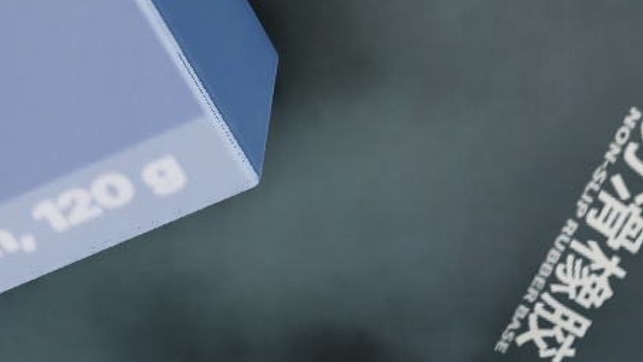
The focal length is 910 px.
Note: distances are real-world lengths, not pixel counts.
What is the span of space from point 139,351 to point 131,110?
75mm

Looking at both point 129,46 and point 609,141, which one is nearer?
point 129,46

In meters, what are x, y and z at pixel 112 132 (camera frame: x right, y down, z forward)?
(-0.019, -0.004, 0.086)

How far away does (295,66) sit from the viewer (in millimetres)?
124

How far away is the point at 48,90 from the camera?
0.083 metres

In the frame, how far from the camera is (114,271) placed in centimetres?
14.2

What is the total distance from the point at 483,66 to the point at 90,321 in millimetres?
73

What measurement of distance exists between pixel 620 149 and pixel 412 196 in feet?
0.102

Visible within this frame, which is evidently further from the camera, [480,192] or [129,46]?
[480,192]

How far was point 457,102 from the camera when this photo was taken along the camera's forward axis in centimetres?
12.6

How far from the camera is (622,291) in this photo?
0.469ft

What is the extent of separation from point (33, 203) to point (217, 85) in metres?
0.021

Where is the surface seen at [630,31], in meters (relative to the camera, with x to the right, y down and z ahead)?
(0.042, -0.020, 0.121)

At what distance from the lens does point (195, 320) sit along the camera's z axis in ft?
0.480

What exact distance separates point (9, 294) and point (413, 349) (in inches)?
2.53

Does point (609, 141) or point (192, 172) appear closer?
point (192, 172)

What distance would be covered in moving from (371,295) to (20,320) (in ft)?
0.181

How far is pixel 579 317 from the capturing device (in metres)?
0.146

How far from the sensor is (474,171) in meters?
0.132

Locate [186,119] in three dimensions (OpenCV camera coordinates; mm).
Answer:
(-12, -6, 85)

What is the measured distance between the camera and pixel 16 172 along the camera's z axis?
0.288 ft
